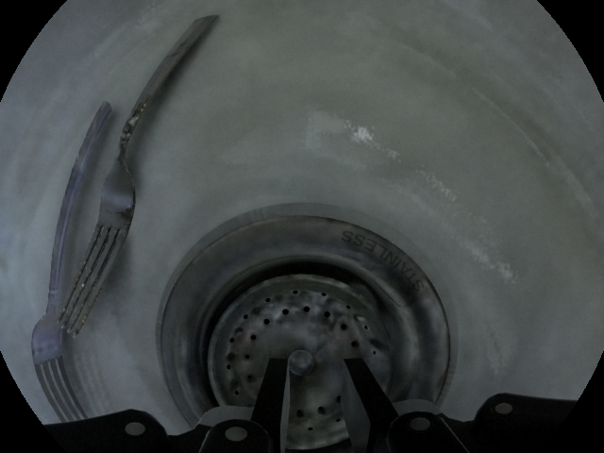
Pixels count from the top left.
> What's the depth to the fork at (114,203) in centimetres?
7.7 cm
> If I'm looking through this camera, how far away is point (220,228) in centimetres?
7.9 cm
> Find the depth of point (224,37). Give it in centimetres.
9.6 cm
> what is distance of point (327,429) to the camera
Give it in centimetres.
7.0 cm
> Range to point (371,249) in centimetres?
7.4 cm
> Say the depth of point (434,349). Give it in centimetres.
6.4 cm
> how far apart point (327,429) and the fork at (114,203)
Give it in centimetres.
13.9 cm
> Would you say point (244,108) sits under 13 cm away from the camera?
Yep
